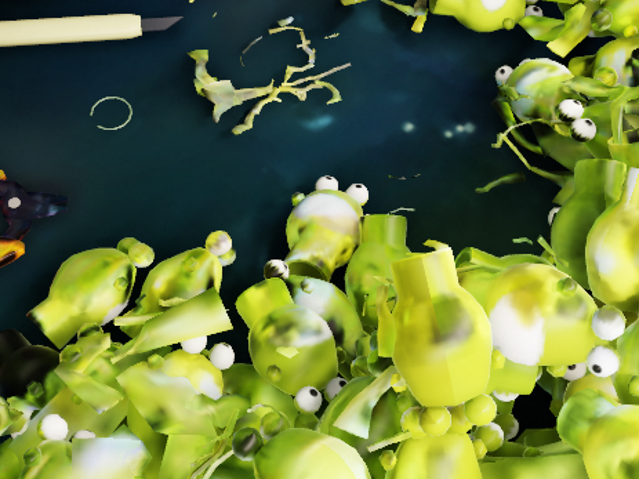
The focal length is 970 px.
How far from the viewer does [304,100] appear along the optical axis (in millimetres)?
483

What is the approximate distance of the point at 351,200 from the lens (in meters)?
0.434

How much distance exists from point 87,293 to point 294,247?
0.290 feet

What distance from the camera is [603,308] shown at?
298 mm

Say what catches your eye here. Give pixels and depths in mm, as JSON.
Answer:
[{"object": "pale yellow trimming knife", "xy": [51, 32], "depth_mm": 494}]

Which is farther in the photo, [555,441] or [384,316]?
[555,441]

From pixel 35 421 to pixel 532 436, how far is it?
191 millimetres

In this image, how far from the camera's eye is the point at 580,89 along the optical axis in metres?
0.437

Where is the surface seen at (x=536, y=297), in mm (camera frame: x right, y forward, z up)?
(67, 301, -18)

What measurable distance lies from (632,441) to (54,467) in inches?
7.23

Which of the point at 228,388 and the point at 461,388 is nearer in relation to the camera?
the point at 461,388

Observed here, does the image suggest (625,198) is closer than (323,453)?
No

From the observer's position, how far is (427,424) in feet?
1.002

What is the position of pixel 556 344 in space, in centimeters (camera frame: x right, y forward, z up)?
(7.4, 30.2, -3.3)

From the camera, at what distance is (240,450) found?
0.305 m

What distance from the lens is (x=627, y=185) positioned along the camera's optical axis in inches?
13.18

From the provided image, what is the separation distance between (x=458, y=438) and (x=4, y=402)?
0.546ft

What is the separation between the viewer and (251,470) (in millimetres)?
379
